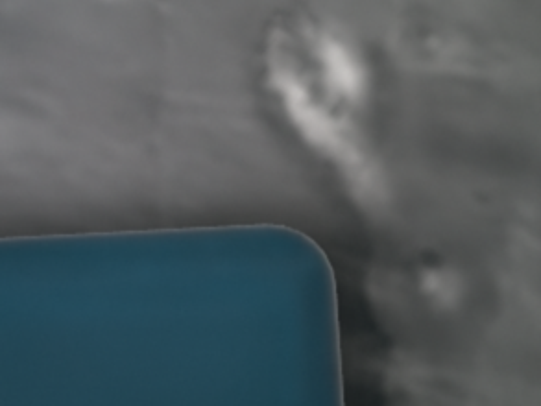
**Question:** What's the depth to the spot at pixel (21, 346)? (in inches) No need to be exact.
**Answer:** 4

**Question:** So how far away from us is the spot at pixel (519, 251) in this picture? (in inches) No need to be exact.
**Answer:** 5

**Question:** Please tell me the depth of the spot at pixel (180, 30) as seen from the camera. (in inches) No need to be exact.
**Answer:** 5

**Question:** Measure the spot at pixel (444, 91) to the spot at pixel (180, 30), straight line. (in inches) No need to be exact.
**Answer:** 1

**Question:** Where along the depth axis is the spot at pixel (215, 281), counting from the camera? (in inches) No need to be exact.
**Answer:** 4

**Question:** If I'm looking through this camera, how far away is the spot at pixel (320, 56)? (in inches) No need to be exact.
**Answer:** 5

**Question:** Depth to the spot at pixel (444, 91), please. (in inches) No need to be exact.
**Answer:** 5

